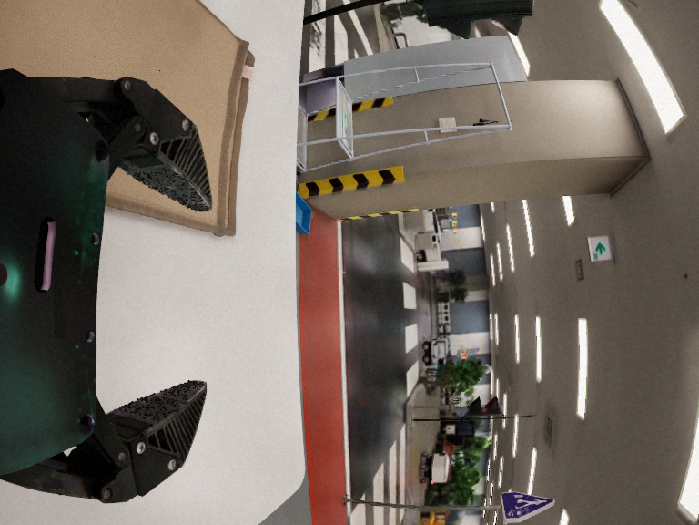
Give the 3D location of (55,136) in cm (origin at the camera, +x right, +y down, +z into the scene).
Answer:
(-6.5, -2.8, 4.8)

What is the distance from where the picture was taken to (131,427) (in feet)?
0.310

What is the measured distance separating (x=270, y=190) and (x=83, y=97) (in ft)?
1.534

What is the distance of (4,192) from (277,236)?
19.85 inches

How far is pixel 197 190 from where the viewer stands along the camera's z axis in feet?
0.475

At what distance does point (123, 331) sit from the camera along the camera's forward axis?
25.0 centimetres

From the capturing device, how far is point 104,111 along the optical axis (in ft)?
0.258

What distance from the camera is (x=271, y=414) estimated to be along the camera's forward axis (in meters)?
0.463

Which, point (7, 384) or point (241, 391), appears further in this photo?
point (241, 391)

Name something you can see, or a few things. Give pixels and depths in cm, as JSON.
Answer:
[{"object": "rack", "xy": [339, 137], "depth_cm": 197.7}]

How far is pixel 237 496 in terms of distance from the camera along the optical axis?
34.9 centimetres

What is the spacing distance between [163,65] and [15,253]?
0.367m

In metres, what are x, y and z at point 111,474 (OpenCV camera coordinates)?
(-0.079, 0.071, 0.072)

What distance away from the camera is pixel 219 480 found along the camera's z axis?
1.075 feet

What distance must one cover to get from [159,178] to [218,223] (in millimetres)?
275

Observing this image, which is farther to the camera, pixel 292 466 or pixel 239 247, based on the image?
pixel 292 466

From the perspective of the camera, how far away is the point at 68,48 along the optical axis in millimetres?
168

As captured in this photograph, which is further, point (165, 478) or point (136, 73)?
point (136, 73)
